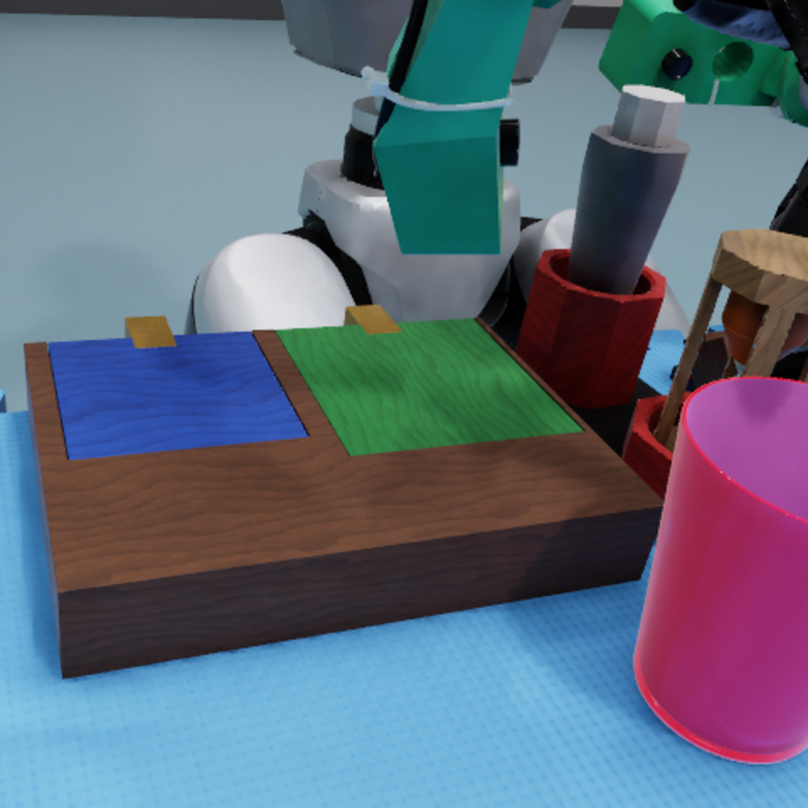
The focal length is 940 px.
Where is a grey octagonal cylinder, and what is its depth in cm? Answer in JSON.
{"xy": [645, 106], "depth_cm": 34.5}
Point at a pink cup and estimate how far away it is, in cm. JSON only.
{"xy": [783, 542], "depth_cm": 21.0}
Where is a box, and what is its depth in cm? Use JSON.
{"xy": [248, 517], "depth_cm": 27.1}
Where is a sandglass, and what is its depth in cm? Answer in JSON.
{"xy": [795, 290], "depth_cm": 29.1}
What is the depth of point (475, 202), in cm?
27.3
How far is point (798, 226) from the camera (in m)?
0.407
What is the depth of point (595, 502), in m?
0.296
